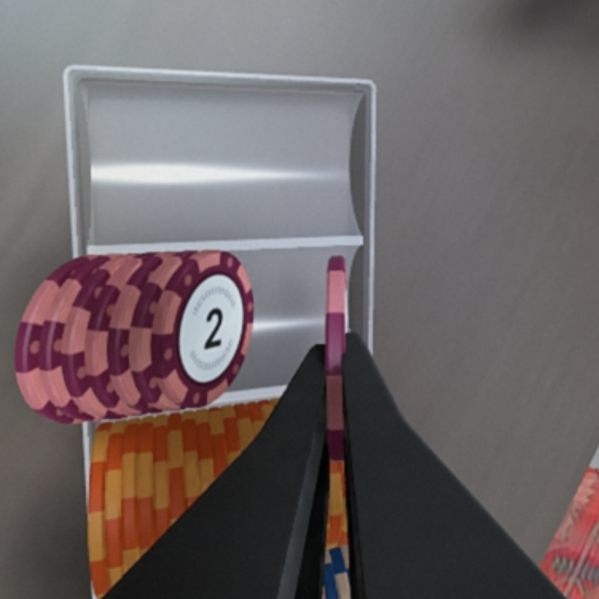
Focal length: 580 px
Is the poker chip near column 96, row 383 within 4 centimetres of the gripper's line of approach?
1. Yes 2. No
2. No
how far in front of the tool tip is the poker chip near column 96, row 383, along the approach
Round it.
1 centimetre
